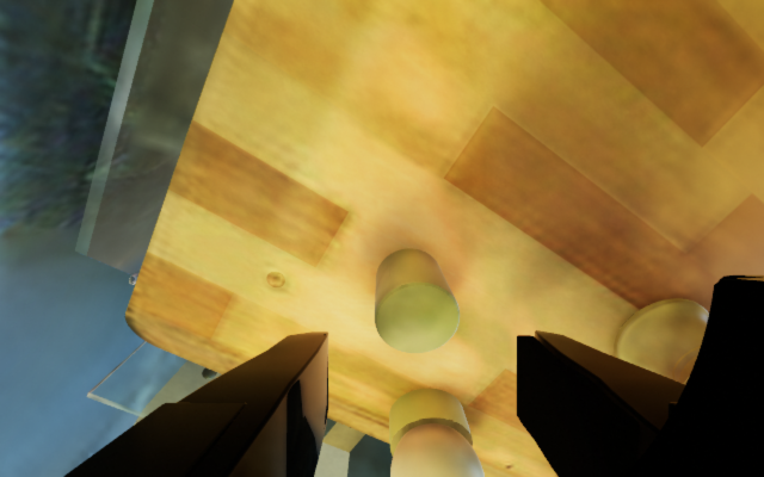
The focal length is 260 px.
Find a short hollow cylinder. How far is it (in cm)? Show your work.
Position in the image: (413, 414)
Edges: (389, 423), (465, 415)
Size in the image = √((465 - 389)² + (423 - 415)²) = 76 px
True size ≈ 3.8 cm
Depth = focal length · true size / size in the image = 260 · 3.8 / 76 = 13.0 cm
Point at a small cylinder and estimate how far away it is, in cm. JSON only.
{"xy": [410, 309], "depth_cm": 8.3}
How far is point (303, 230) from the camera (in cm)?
10.5
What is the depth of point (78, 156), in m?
0.129
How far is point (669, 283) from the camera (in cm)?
11.4
